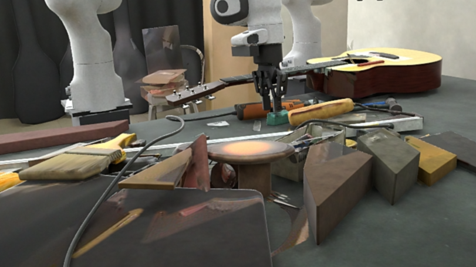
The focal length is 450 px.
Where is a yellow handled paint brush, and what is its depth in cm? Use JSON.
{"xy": [85, 162], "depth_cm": 74.6}
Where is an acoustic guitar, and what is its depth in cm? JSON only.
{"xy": [404, 77], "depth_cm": 139.3}
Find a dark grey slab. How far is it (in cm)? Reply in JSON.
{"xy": [465, 152], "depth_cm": 89.4}
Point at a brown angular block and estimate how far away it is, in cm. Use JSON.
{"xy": [334, 169], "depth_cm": 71.0}
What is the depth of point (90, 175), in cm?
72.3
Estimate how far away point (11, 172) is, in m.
0.857
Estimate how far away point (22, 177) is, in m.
0.724
